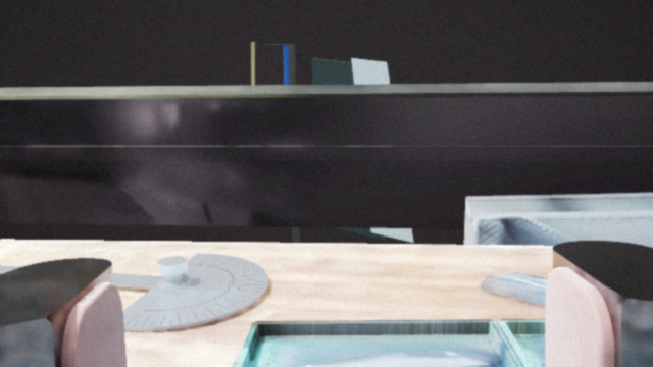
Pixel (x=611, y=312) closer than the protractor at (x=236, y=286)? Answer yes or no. Yes
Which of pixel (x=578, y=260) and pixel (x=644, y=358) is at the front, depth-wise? pixel (x=644, y=358)
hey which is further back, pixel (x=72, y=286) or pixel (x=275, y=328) pixel (x=275, y=328)
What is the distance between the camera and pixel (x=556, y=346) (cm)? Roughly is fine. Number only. 12
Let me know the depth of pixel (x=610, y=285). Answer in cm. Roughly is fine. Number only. 10
